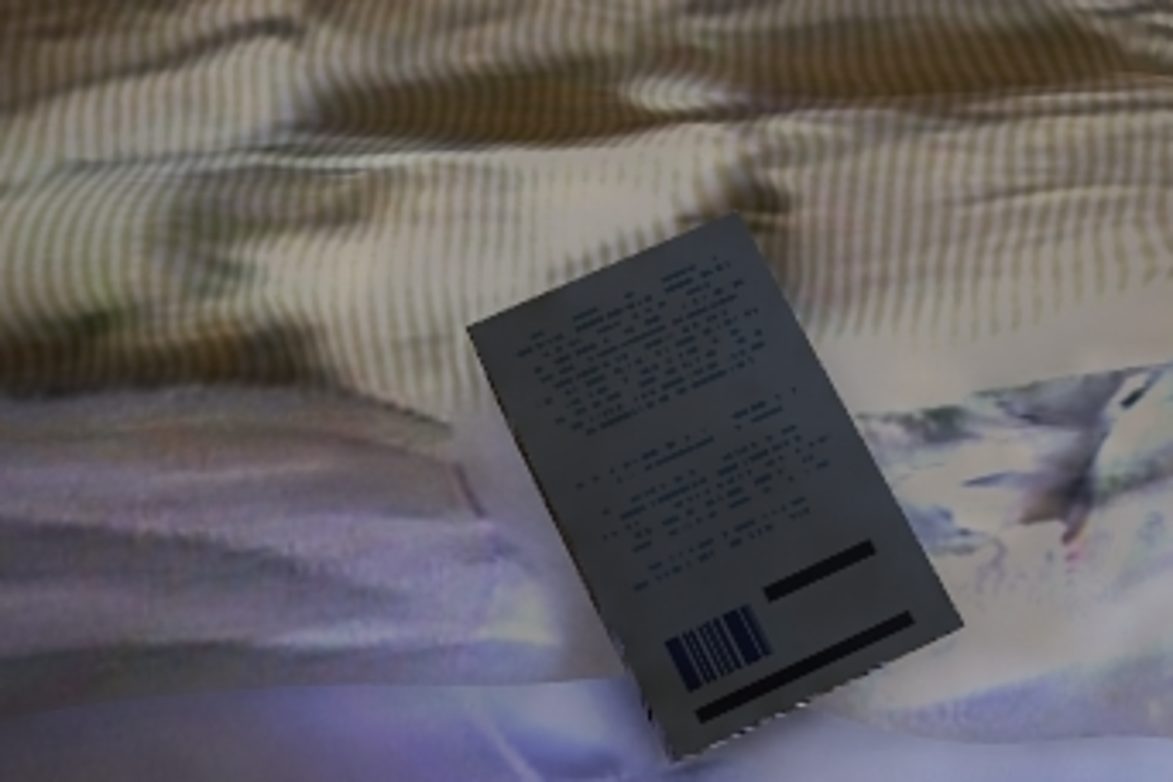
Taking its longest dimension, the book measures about 7.7 in.
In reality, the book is 5.1 in wide.
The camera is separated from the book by 28.6 in.
